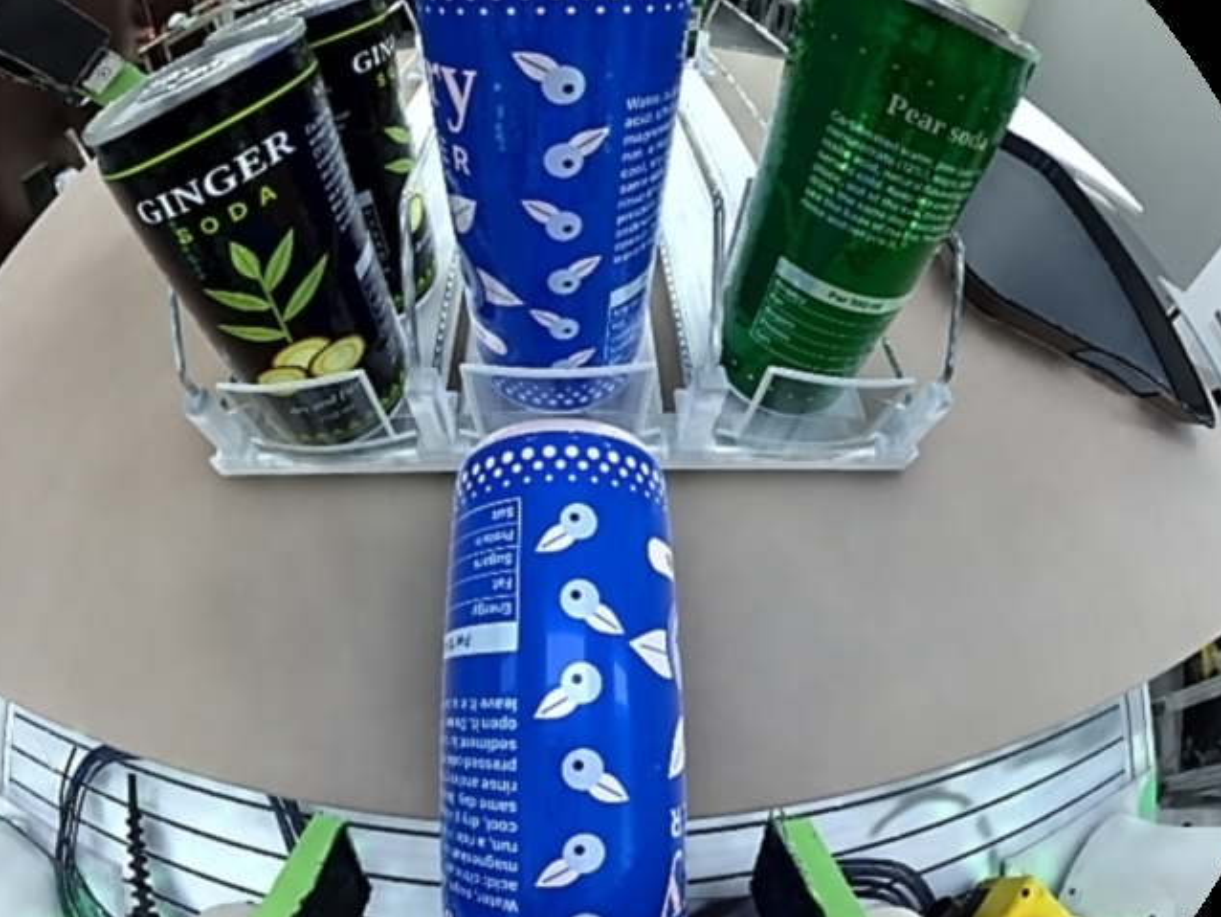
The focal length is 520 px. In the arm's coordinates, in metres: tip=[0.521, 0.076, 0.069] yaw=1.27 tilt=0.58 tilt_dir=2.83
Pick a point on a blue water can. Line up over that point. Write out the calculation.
Blue water can: pixel (540, 556)
Spot straight below the gripper: (562, 816)
Offset right in the picture ~ -0.004 m
Offset up in the picture ~ 0.056 m
Picture right, in the arm's axes = (cos(yaw), sin(yaw)) = (cos(1.27), sin(1.27)) = (0.296, 0.955)
Picture up, in the arm's axes = (-sin(yaw), cos(yaw)) = (-0.955, 0.296)
Move = offset right * picture right + offset up * picture up = -0.004 * (0.296, 0.955) + 0.056 * (-0.955, 0.296) = (-0.055, 0.013) m
Target = tip + move = (0.521, 0.076) + (-0.055, 0.013) = (0.466, 0.089) m
Distance to move = sqrt((-0.055)**2 + 0.013**2) = 0.057 m
Lined up before the move (within 0.02 m)? 0.057 >= 0.02, so no
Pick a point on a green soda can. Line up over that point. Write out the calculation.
Green soda can: pixel (833, 188)
Spot straight below the gripper: (562, 816)
Offset right in the picture ~ 0.057 m
Offset up in the picture ~ 0.120 m
Picture right, in the arm's axes = (cos(yaw), sin(yaw)) = (cos(1.27), sin(1.27)) = (0.296, 0.955)
Picture up, in the arm's axes = (-sin(yaw), cos(yaw)) = (-0.955, 0.296)
Move = offset right * picture right + offset up * picture up = 0.057 * (0.296, 0.955) + 0.120 * (-0.955, 0.296) = (-0.098, 0.090) m
Target = tip + move = (0.521, 0.076) + (-0.098, 0.090) = (0.423, 0.166) m
Distance to move = sqrt((-0.098)**2 + 0.090**2) = 0.133 m
Lined up before the move (within 0.02 m)? 0.133 >= 0.02, so no
